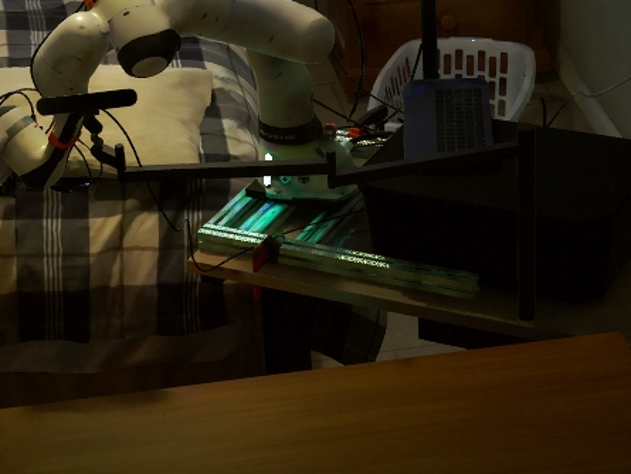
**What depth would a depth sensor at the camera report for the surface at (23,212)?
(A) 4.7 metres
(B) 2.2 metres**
(A) 4.7 metres

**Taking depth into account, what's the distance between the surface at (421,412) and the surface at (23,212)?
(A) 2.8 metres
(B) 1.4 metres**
(B) 1.4 metres

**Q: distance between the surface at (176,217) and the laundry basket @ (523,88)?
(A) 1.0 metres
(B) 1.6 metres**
(B) 1.6 metres

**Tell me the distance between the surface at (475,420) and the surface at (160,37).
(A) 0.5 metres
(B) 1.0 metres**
(B) 1.0 metres

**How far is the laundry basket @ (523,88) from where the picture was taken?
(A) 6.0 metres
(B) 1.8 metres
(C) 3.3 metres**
(A) 6.0 metres

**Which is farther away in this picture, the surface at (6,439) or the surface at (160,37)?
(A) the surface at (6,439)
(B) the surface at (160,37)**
(B) the surface at (160,37)

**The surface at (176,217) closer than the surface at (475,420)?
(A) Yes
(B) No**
(B) No

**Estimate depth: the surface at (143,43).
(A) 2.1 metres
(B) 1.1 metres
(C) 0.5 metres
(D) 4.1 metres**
(D) 4.1 metres

